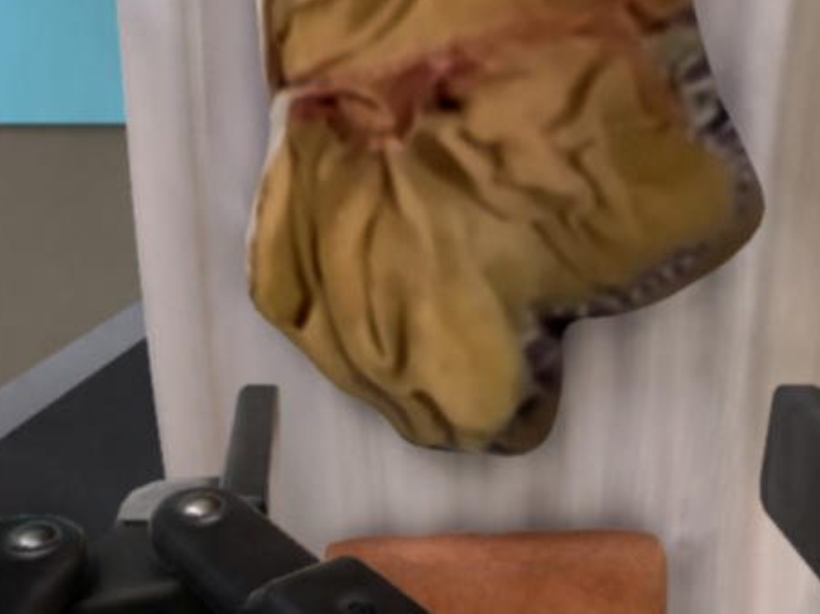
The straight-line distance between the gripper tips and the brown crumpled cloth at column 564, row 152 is 0.091 m.
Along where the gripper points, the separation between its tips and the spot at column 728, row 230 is 0.071 m.
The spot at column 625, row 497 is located 0.148 m from the end effector's fingertips.
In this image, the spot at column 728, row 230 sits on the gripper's right.
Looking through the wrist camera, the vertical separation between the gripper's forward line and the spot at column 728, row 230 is 0.014 m up.
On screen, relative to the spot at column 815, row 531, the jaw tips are higher.
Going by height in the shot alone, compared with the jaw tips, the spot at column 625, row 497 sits lower.
